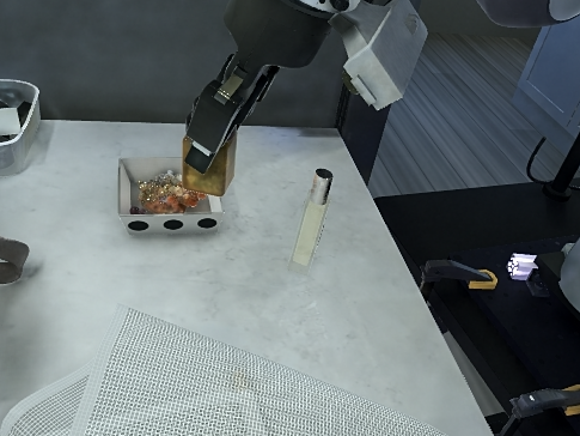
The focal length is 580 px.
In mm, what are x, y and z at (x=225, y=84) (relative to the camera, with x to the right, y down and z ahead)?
(-46, -95, 411)

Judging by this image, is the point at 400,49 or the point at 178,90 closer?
the point at 400,49

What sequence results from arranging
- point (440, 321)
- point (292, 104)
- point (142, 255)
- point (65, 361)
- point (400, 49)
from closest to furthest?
point (400, 49) → point (65, 361) → point (142, 255) → point (440, 321) → point (292, 104)

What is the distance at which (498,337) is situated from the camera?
70.3 cm

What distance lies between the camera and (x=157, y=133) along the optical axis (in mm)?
765

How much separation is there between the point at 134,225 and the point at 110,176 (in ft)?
0.38

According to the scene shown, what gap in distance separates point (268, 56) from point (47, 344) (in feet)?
0.99

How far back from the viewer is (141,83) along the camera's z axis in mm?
771

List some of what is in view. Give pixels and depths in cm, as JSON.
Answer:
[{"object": "slim clear perfume bottle", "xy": [311, 234], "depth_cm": 56.6}]

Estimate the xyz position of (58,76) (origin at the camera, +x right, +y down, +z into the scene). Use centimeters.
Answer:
(-30.1, -18.4, 74.3)

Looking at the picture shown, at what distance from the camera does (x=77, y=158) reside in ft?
2.28

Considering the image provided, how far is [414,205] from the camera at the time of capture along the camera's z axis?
89.8 cm

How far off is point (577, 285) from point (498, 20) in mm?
443

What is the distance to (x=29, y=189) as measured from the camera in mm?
635

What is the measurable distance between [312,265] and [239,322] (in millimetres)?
115

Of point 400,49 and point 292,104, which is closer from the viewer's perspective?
point 400,49

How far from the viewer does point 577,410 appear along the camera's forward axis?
60.7 cm

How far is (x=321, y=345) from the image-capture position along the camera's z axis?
0.53 meters
